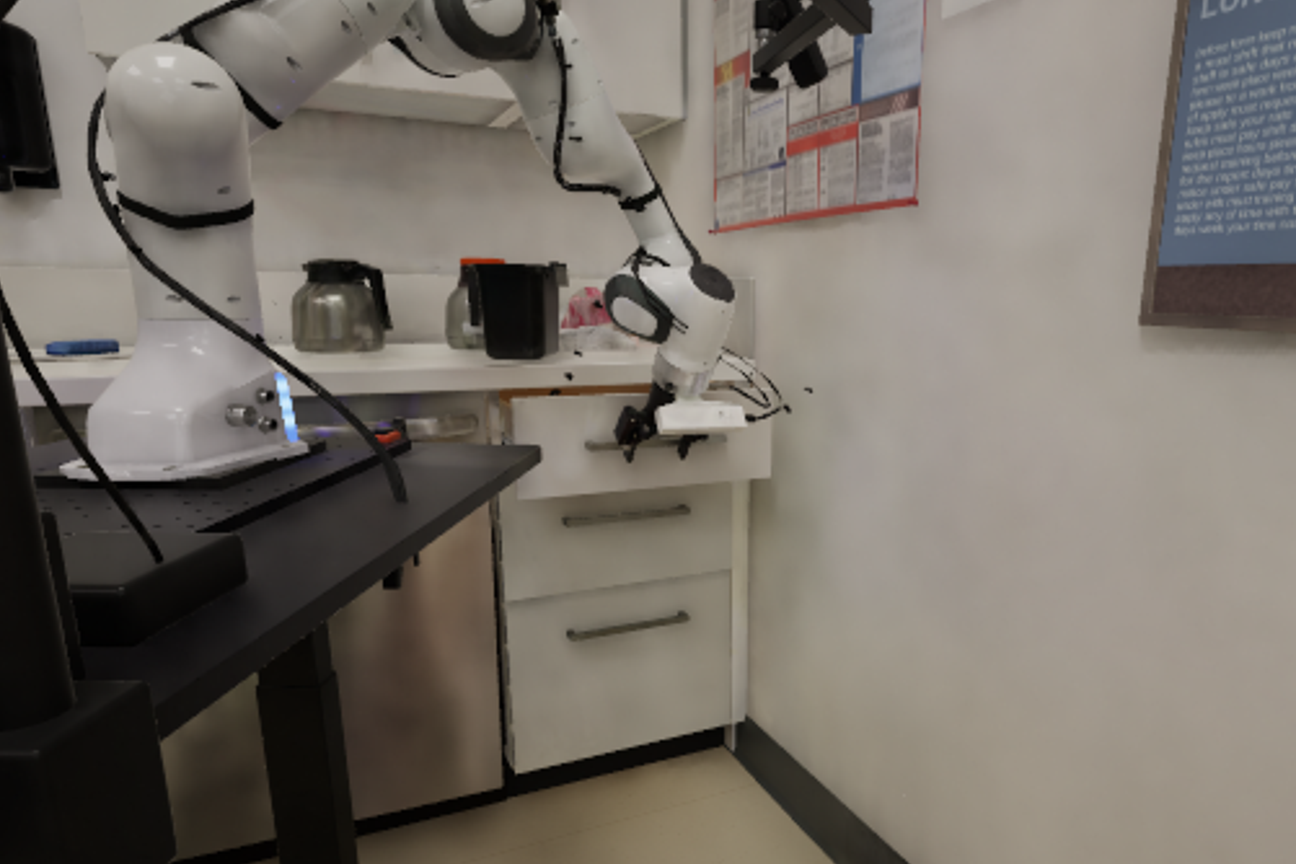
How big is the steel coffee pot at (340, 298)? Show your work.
Real span ≈ 17.8 cm
Opposite edges: (289, 309), (387, 309)
Span in pixels = 387 - 289 = 98 px
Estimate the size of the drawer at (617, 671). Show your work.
Real span ≈ 44.4 cm
Opposite edges: (509, 687), (729, 655)
Span in pixels = √((729 - 509)² + (687 - 655)²) = 222 px
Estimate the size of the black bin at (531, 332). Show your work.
Real span ≈ 16.1 cm
Opposite edges: (520, 264), (524, 359)
Span in pixels = √((524 - 520)² + (359 - 264)²) = 95 px
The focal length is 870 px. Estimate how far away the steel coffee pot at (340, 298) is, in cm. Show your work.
Distance from the camera = focal length × real span / span in pixels = 870 × 17.8 / 98 = 158.0 cm
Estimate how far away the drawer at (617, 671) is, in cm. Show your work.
Distance from the camera = focal length × real span / span in pixels = 870 × 44.4 / 222 = 174.0 cm
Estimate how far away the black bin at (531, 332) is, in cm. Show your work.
Distance from the camera = focal length × real span / span in pixels = 870 × 16.1 / 95 = 147.4 cm
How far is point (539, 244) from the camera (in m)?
2.035
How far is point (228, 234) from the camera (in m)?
0.858
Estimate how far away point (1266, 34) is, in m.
0.732
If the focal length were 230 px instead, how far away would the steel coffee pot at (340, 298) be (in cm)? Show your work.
Distance from the camera = focal length × real span / span in pixels = 230 × 17.8 / 98 = 41.8 cm
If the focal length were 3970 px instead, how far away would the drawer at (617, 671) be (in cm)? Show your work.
Distance from the camera = focal length × real span / span in pixels = 3970 × 44.4 / 222 = 794.0 cm
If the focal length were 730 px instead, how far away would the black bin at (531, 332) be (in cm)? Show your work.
Distance from the camera = focal length × real span / span in pixels = 730 × 16.1 / 95 = 123.7 cm
